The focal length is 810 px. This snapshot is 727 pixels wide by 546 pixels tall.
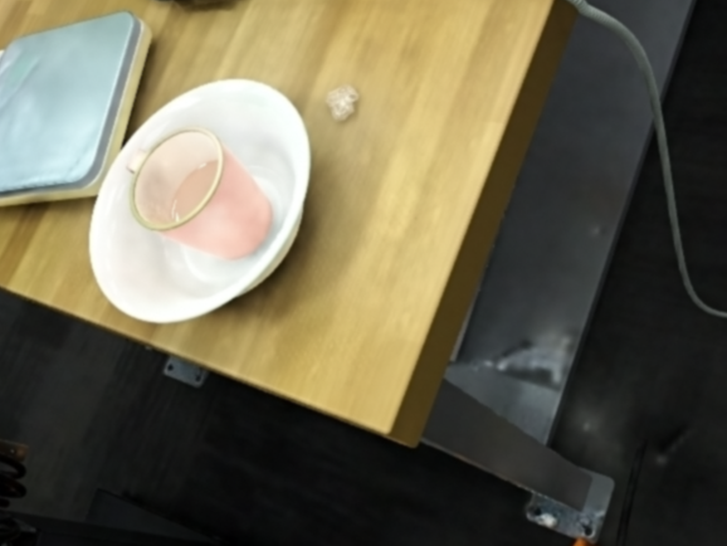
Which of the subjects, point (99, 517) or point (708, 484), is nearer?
point (708, 484)

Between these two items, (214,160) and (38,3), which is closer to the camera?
(214,160)

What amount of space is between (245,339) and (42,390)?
4.096ft

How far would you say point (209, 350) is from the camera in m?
0.490

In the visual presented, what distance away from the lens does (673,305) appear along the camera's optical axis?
3.590ft

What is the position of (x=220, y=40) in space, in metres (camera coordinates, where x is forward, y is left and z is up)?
(0.594, 0.106, 0.172)

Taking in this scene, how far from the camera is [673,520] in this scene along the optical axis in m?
0.998

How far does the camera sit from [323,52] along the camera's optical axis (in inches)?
21.31

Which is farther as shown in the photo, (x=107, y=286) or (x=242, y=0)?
(x=242, y=0)

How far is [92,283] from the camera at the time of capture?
0.559 m

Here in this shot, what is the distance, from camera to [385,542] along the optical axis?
1151mm

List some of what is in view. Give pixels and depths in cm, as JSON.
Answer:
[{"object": "pink cup", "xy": [194, 198], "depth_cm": 48.8}, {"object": "scale", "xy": [68, 94], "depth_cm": 61.0}]

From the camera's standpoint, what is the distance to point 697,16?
4.066 feet

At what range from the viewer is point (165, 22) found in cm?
63.4

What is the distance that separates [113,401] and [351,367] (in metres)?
1.152

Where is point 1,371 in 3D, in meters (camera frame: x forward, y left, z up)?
(1.652, 0.746, -0.204)

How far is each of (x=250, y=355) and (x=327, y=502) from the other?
79.7 cm

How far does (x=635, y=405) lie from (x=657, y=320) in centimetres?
12.1
